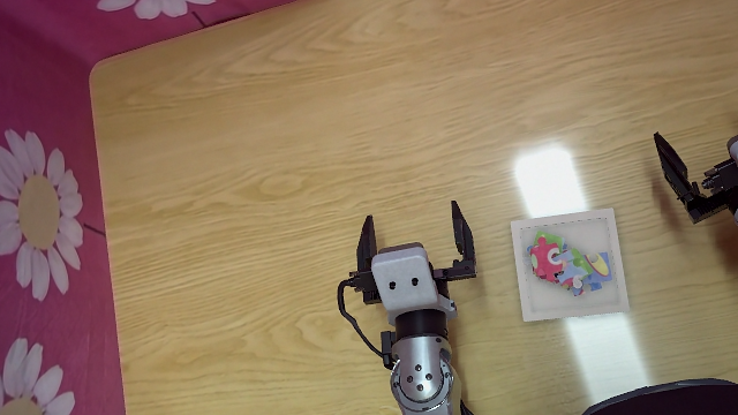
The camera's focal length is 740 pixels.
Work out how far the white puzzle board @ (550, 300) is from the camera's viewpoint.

~79.1 centimetres

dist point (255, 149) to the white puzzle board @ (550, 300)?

~39.5 centimetres

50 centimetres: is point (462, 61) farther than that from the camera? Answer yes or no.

yes

